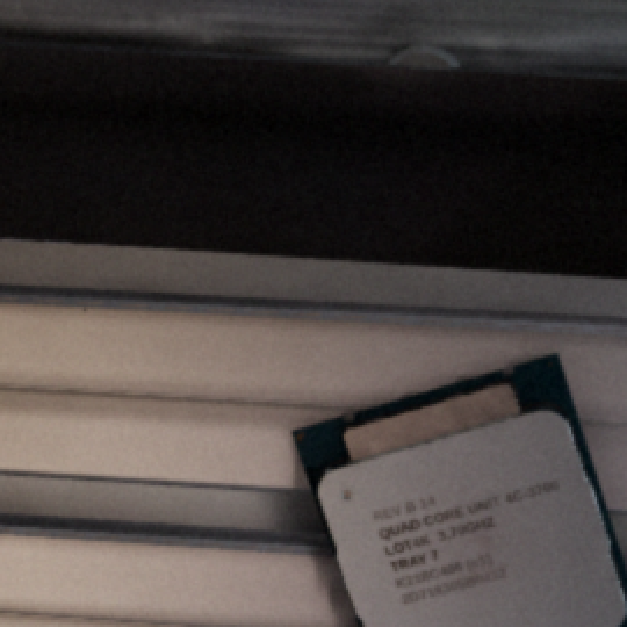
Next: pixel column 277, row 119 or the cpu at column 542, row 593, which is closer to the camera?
pixel column 277, row 119
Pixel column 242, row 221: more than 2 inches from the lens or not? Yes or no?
Yes
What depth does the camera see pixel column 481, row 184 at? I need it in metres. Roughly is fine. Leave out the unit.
0.11
